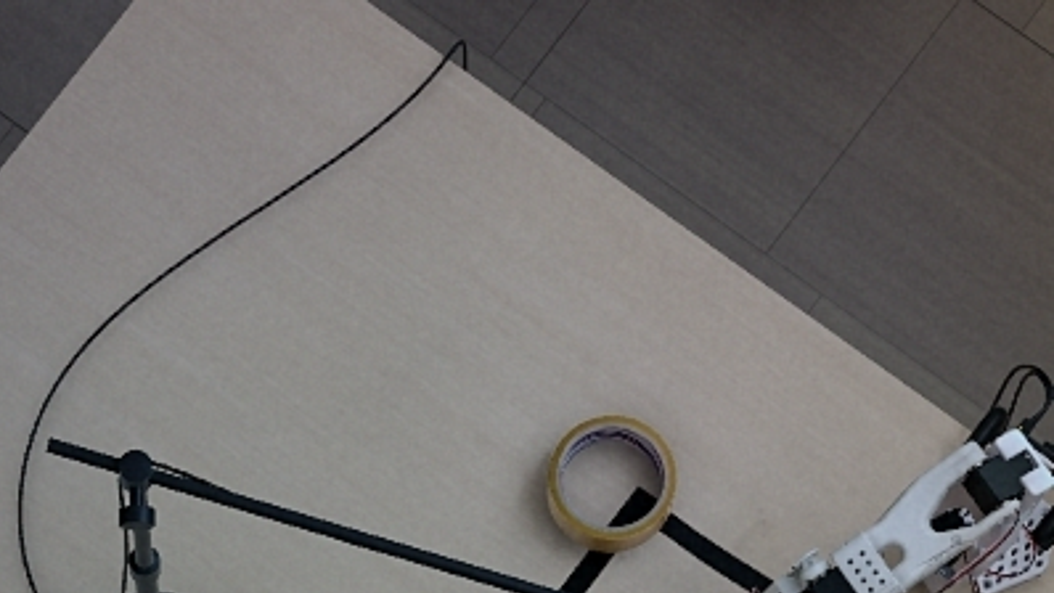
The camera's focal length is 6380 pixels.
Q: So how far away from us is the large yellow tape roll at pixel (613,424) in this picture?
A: 16ft.
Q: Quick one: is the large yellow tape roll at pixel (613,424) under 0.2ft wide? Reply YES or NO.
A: NO.
